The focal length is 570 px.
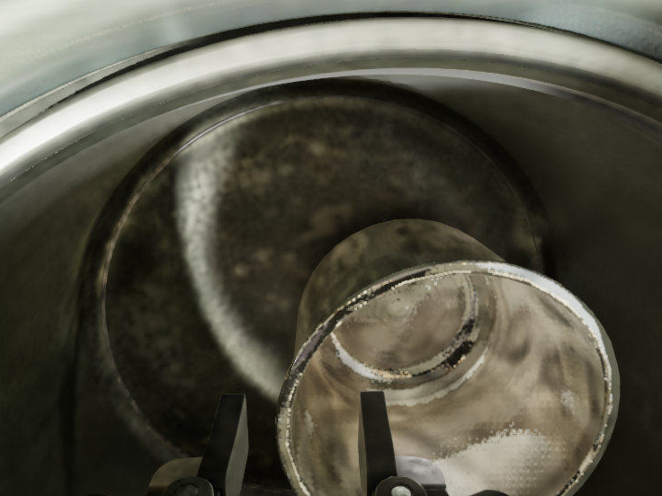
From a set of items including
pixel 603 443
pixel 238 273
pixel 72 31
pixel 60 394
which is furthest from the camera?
pixel 238 273

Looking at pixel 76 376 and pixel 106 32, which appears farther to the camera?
pixel 76 376

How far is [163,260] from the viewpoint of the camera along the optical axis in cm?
22.9

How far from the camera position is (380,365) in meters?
0.256

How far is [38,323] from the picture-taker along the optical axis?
187 millimetres

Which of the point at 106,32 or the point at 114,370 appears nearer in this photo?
the point at 106,32

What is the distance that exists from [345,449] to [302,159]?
112 millimetres

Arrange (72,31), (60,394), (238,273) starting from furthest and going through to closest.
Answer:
(238,273) > (60,394) > (72,31)

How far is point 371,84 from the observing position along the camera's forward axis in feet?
0.689

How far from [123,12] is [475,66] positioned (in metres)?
0.050

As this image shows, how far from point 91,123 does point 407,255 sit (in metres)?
0.115

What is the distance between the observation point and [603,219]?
18.7 centimetres

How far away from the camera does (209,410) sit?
255 mm

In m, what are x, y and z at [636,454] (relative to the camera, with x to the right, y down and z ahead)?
(0.108, 0.073, 0.201)

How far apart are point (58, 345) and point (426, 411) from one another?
0.496ft

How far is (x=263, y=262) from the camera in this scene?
0.768ft

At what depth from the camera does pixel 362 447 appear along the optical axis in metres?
0.155

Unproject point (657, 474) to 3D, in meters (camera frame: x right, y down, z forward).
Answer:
(0.109, 0.076, 0.191)

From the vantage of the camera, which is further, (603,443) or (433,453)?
(433,453)

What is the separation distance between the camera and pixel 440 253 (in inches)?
6.86

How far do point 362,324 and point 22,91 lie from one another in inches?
7.42

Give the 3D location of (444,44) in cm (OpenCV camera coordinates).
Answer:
(1.6, -2.8, 8.0)

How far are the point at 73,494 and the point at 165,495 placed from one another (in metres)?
0.098
